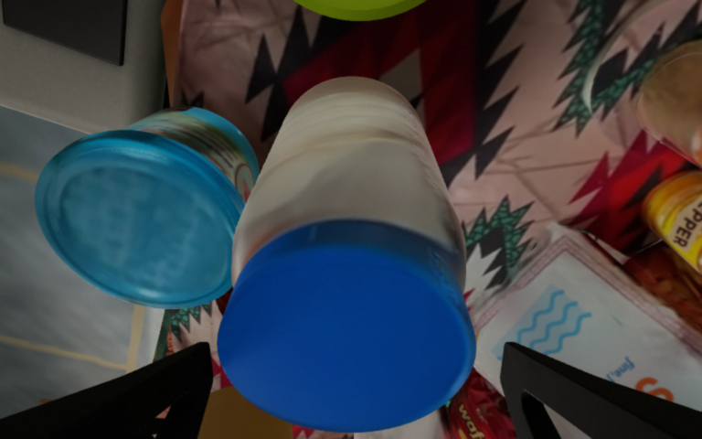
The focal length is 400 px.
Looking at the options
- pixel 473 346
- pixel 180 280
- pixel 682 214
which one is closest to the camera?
pixel 473 346

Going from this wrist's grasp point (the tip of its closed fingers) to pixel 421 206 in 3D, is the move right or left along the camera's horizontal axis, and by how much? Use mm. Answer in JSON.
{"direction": "right", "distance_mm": 21}

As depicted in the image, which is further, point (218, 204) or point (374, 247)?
point (218, 204)

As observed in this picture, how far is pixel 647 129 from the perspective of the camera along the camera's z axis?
24.6cm

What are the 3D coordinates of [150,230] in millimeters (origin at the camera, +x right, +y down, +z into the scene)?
(-101, 6, 204)

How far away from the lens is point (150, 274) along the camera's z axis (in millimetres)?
221

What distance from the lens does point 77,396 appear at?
0.08 m

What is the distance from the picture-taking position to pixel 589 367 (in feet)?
0.95

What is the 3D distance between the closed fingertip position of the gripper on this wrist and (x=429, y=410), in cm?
3.4

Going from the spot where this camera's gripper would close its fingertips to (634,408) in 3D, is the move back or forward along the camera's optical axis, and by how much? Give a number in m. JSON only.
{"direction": "back", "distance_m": 0.053}

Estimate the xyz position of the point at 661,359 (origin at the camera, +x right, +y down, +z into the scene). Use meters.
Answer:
(0.209, 0.095, 0.273)

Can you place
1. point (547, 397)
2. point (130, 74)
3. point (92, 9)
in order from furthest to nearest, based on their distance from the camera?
point (130, 74) > point (92, 9) > point (547, 397)

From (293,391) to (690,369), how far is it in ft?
0.92

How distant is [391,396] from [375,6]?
0.543 ft

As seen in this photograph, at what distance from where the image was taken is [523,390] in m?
0.11

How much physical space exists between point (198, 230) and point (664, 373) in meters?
0.31

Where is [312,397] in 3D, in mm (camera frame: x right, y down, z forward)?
(-13, 58, 132)

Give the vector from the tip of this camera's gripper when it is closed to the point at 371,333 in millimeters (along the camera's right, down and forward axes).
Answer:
(4, -10, -8)

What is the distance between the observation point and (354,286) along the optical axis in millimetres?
106

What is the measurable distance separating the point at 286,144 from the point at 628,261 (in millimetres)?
291

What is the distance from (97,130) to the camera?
0.61m

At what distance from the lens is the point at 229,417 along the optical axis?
14.34 inches

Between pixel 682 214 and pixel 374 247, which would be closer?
pixel 374 247

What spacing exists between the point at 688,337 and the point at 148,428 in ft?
1.53

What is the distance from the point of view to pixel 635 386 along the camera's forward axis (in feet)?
0.92

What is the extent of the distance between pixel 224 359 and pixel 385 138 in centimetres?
9.8

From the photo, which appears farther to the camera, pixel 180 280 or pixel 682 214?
pixel 682 214
